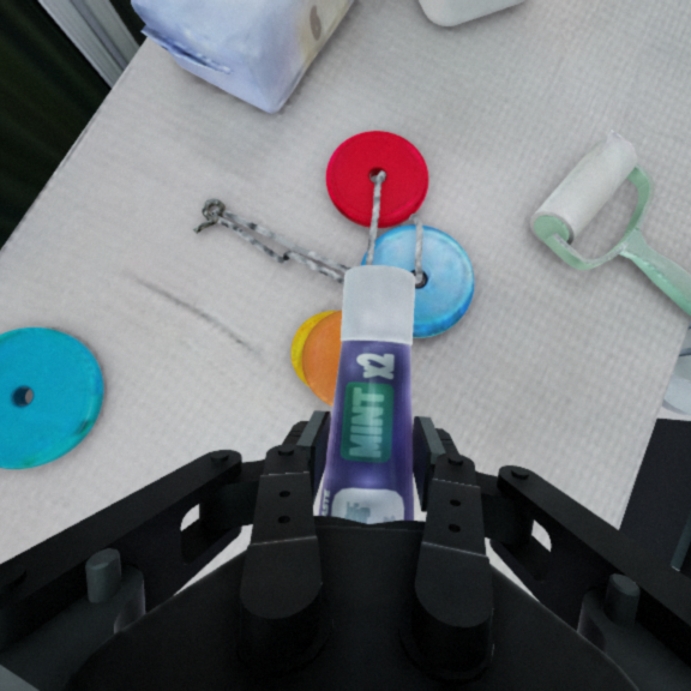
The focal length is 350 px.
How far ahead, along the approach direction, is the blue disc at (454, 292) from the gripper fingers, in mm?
183 mm
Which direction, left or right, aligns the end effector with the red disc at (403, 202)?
Right
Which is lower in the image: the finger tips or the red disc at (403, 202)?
The finger tips
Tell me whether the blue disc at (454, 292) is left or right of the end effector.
Right
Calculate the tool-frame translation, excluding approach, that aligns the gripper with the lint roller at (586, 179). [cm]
Right by 18.7 cm and up by 15.8 cm
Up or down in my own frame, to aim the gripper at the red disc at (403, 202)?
Up
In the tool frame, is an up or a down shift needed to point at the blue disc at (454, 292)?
Up
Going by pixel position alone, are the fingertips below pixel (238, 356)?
Yes
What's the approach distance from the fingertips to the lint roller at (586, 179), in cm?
18.6 cm
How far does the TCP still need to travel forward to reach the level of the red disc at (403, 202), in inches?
8.1 in
